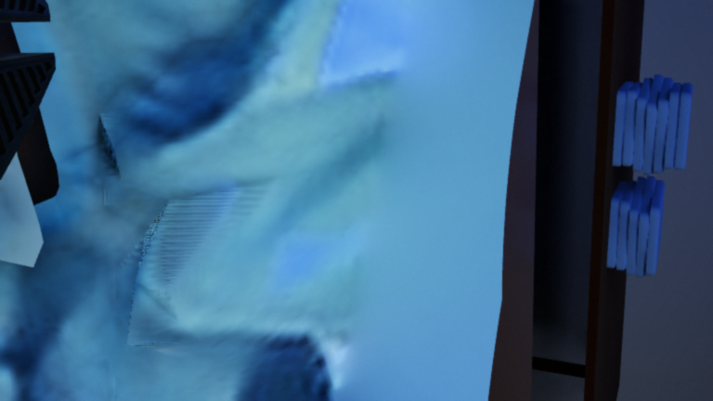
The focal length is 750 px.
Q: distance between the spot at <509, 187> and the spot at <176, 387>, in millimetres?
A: Close to 966 millimetres.
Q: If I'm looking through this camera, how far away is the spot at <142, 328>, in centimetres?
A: It's about 16.9 centimetres away.
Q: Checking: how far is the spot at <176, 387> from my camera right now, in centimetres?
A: The spot at <176, 387> sits about 22.5 centimetres away.
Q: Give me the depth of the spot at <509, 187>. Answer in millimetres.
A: Looks like 1144 millimetres.
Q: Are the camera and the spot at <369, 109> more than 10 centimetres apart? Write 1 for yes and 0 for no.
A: 1
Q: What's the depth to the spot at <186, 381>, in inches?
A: Roughly 8.7 inches.
